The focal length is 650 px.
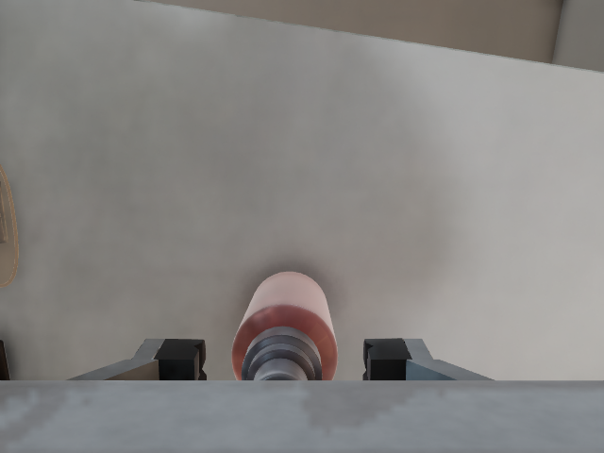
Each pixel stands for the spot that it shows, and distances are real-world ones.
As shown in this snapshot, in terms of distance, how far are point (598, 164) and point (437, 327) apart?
0.087 meters

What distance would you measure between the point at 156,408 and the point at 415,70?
181 millimetres

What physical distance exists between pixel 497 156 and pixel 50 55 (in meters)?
0.174

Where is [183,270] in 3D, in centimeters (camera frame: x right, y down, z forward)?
(-4.5, 1.7, 25.1)

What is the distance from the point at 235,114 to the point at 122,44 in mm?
50

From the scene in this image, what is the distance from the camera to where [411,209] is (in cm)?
25.0

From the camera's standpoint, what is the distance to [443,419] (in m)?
0.100

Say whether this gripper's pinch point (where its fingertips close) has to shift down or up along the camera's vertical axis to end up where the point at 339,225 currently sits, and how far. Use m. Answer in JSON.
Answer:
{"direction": "up", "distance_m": 0.036}

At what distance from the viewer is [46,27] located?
0.246 m

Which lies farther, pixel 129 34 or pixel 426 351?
pixel 129 34

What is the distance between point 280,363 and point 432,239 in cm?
12.2

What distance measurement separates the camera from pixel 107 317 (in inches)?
9.93

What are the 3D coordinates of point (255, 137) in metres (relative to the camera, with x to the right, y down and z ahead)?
(-0.018, -0.034, 0.249)

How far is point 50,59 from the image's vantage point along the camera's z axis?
24.7 cm

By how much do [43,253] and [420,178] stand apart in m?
0.147

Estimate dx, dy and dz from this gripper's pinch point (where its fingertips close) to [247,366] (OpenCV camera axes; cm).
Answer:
(-0.9, -0.2, -1.2)

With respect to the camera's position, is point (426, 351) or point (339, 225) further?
point (339, 225)

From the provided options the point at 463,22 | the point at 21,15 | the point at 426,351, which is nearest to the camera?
the point at 426,351

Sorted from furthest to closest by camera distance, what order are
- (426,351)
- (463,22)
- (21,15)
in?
(463,22)
(21,15)
(426,351)

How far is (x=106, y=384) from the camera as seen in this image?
0.371 feet

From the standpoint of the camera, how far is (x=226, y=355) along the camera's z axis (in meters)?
0.253

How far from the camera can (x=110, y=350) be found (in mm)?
253

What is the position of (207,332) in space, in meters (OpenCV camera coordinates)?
(-0.037, 0.041, 0.253)

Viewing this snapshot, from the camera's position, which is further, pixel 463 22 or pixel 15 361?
pixel 463 22

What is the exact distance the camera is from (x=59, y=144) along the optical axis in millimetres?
249

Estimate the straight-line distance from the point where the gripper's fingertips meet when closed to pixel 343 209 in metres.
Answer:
0.093

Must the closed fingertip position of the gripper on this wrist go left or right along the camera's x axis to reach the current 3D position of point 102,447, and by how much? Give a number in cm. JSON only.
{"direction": "left", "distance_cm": 2.4}
